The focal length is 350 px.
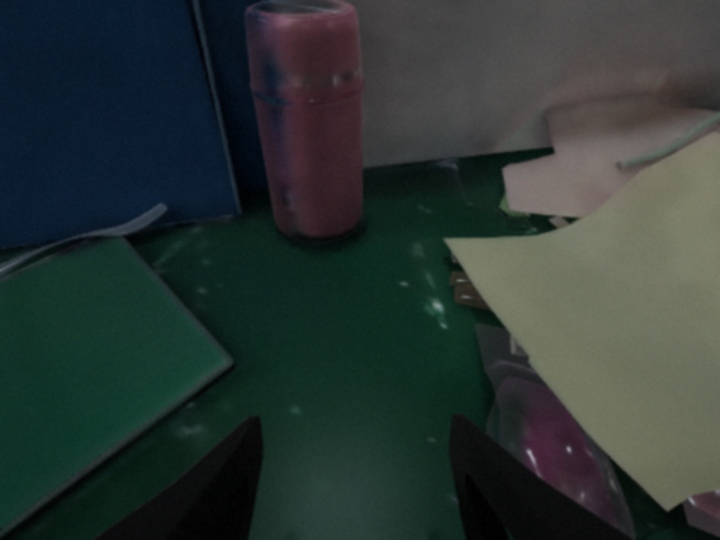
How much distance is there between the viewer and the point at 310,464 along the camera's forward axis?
16.6 centimetres

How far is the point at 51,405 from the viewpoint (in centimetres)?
17.6

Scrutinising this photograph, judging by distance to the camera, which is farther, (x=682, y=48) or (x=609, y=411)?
(x=682, y=48)

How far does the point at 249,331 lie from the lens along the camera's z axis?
0.218 metres

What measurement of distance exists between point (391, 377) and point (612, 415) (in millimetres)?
103

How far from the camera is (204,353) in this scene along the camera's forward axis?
198mm

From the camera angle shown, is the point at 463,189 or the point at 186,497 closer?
the point at 186,497

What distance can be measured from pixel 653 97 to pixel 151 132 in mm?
484

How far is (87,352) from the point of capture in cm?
19.8

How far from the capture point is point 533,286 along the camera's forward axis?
0.227m

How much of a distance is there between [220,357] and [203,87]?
0.187 metres

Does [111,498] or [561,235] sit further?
[561,235]

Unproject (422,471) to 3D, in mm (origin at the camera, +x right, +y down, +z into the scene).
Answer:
(29, 94, 164)

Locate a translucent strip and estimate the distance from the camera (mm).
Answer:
[4,267], 241 mm

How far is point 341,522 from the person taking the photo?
15.0 centimetres

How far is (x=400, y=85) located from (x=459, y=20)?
2.48 inches

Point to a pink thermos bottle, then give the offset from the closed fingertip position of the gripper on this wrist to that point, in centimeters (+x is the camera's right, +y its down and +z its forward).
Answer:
(315, 206), offset (-3.0, -9.2, 14.9)

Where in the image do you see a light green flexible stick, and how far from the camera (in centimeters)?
(684, 137), 33.6 centimeters

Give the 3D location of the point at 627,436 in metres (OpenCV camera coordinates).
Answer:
(0.111, 0.069, 0.147)

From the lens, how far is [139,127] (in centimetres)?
25.0
